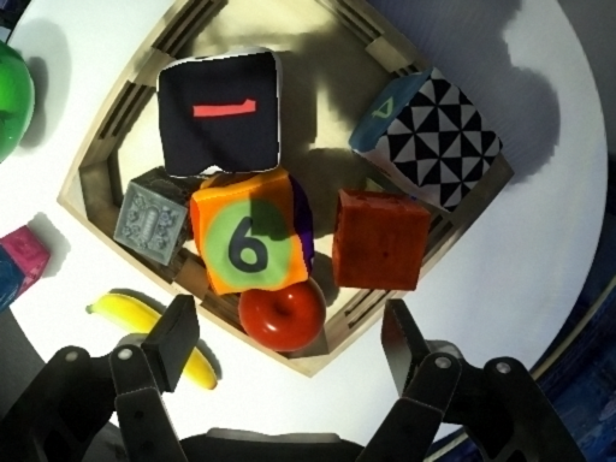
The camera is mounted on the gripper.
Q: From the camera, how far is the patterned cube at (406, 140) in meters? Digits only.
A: 0.185
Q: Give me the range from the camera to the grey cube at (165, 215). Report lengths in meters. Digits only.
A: 0.220
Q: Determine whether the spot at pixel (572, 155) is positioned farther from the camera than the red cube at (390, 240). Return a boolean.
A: true
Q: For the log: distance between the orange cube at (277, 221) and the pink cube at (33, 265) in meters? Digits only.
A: 0.289
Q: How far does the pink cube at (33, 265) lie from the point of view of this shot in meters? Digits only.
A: 0.242
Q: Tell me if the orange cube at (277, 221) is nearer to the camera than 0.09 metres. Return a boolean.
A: false
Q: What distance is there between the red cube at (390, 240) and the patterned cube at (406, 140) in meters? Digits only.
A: 0.065
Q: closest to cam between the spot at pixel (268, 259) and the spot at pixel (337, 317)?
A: spot at pixel (268, 259)
